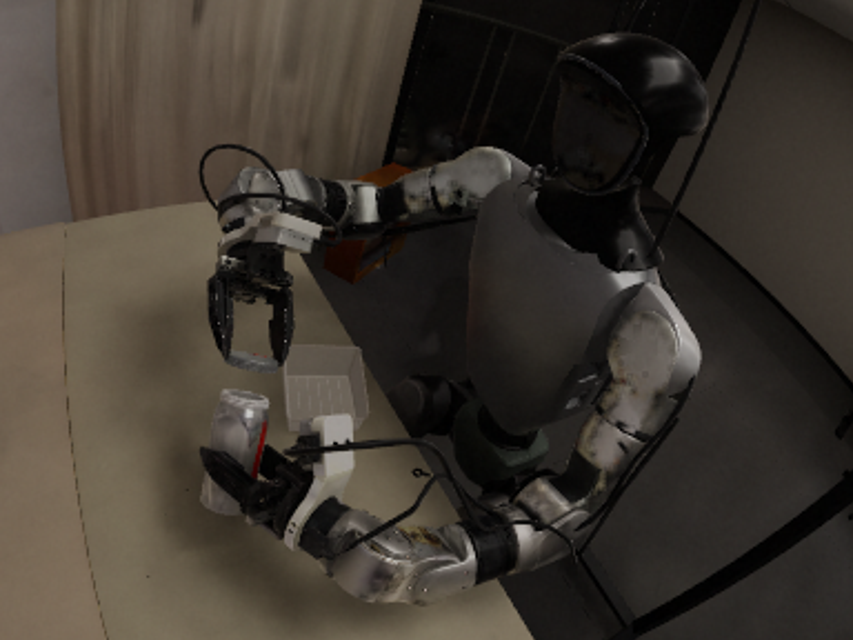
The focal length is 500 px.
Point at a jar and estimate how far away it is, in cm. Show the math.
Pixel: (232, 430)
Opposite edges: (211, 425), (266, 438)
Apparent span = sqrt((266 - 211)**2 + (438 - 425)**2) = 57 px
True span ~ 5.0 cm
Depth = focal length * true span / apparent span = 500 * 5.0 / 57 = 43.9 cm
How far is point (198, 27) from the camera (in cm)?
140.3
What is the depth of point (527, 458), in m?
0.696
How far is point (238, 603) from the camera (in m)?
0.435
